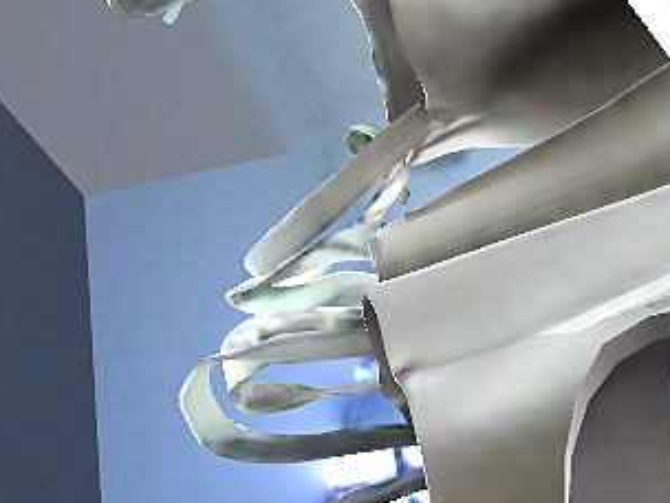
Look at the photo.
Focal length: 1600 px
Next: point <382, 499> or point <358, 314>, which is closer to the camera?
point <358, 314>
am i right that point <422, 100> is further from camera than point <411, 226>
Yes.
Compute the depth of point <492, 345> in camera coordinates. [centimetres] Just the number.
72.0
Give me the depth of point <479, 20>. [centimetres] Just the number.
77.6
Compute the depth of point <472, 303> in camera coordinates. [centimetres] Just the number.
74.0
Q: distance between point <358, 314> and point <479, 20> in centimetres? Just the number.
16.1
